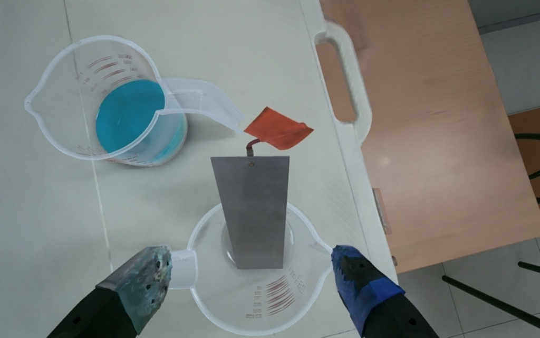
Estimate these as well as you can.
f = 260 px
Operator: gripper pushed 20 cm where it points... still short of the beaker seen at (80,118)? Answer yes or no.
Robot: no
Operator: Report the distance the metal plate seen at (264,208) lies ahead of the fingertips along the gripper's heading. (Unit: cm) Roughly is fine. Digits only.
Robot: 5
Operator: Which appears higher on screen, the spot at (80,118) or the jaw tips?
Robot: the spot at (80,118)
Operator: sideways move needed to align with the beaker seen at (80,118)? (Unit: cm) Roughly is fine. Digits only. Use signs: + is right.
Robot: -15
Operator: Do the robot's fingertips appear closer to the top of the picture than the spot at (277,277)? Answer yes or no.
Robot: yes
